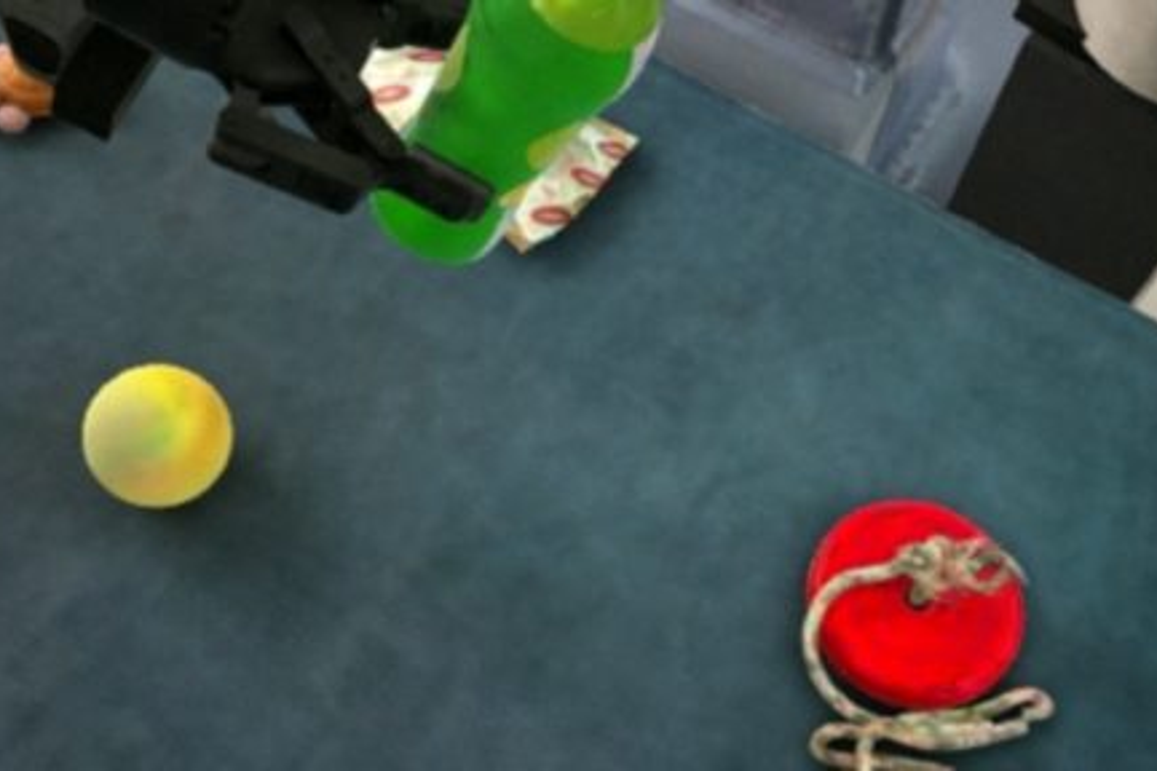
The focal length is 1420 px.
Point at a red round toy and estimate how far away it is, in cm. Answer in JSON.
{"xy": [973, 582], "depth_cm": 64.5}
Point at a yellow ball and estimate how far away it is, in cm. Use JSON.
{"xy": [137, 448], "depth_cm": 60.7}
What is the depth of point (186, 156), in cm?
75.6
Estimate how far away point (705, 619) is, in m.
0.649
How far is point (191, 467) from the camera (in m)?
0.619
